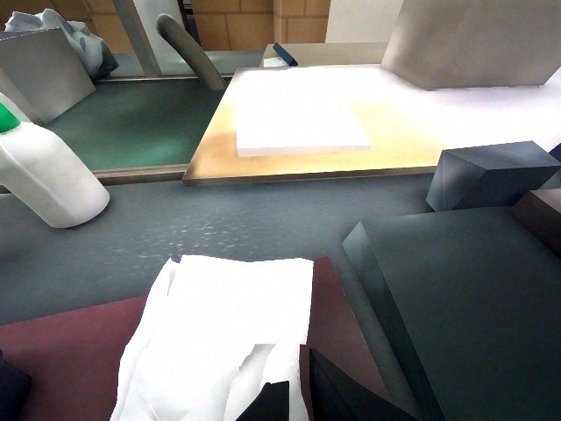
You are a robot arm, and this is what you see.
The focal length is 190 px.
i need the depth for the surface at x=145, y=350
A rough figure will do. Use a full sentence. By my estimate, the surface at x=145, y=350 is 3 inches from the camera.
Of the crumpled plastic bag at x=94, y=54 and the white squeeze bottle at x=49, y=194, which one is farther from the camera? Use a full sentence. Checking the white squeeze bottle at x=49, y=194 against the crumpled plastic bag at x=94, y=54, the farther from the camera turns out to be the crumpled plastic bag.
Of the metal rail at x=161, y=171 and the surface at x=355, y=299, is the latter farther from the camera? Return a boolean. false
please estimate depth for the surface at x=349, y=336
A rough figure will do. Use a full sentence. From the viewpoint of this photo, the surface at x=349, y=336 is 5 inches away.
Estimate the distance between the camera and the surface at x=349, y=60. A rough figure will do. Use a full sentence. In camera coordinates, the surface at x=349, y=60 has a depth of 26 inches.
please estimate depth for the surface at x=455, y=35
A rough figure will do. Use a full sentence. From the viewpoint of this photo, the surface at x=455, y=35 is 14 inches away.
